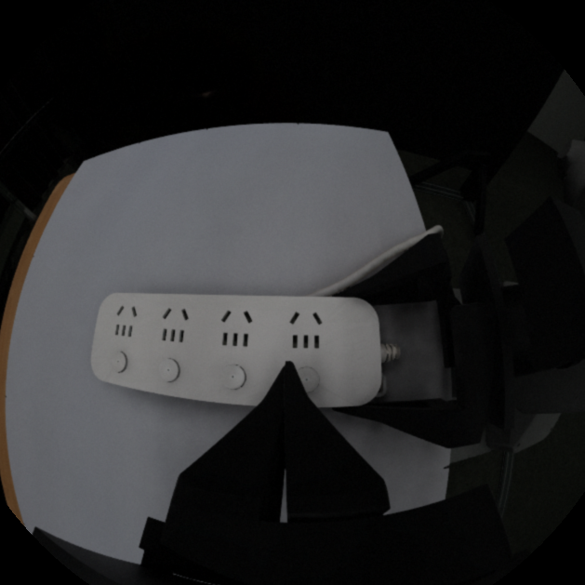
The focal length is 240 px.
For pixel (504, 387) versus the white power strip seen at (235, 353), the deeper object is the white power strip seen at (235, 353).
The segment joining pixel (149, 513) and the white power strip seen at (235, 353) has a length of 170 mm.
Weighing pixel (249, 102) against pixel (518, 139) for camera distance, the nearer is pixel (518, 139).
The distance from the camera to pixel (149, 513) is 115 mm.
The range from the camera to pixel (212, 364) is 135 mm.
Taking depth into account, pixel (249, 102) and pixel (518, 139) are 1373 mm apart.
